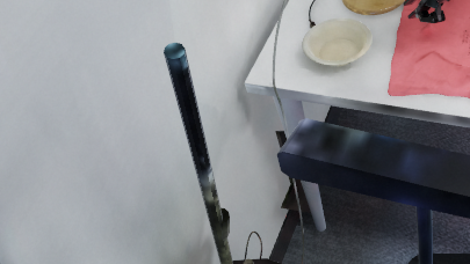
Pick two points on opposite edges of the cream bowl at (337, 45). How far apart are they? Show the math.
Real size ≈ 16.0 cm
Opposite edges: (303, 41), (372, 41)
Size in the image = 372 − 303 = 69 px
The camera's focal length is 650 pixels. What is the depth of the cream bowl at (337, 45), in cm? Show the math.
Depth = focal length × real size / size in the image = 650 × 16.0 / 69 = 150.7 cm
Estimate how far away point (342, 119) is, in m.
2.37
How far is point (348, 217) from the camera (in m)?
2.12
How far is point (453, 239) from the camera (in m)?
2.01
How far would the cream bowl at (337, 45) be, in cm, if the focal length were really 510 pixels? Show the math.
Depth = focal length × real size / size in the image = 510 × 16.0 / 69 = 118.3 cm
